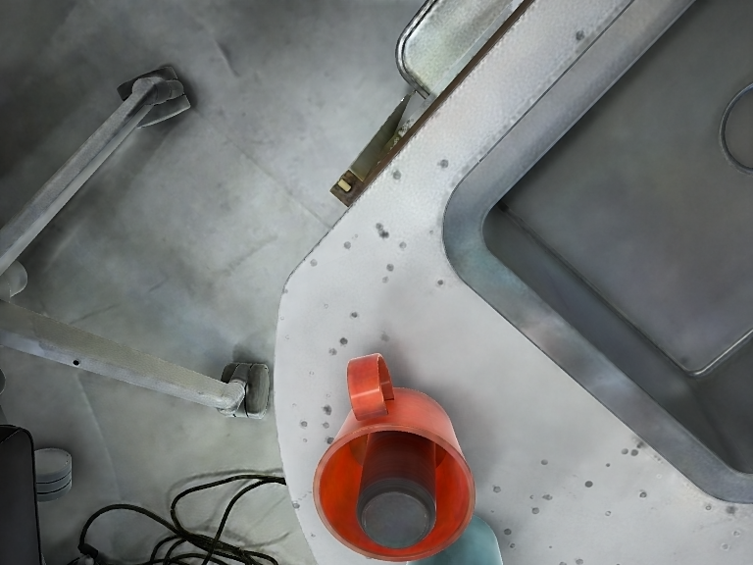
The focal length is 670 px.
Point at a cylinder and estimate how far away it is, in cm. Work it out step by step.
Pixel: (396, 524)
Endpoints: (358, 489), (436, 489)
Size in the image = 436 - 358 = 78 px
True size: about 2.7 cm
Depth = focal length * true size / size in the image = 670 * 2.7 / 78 = 23.2 cm
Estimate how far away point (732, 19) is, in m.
0.278
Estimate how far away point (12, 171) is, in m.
0.841
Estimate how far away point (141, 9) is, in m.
0.766
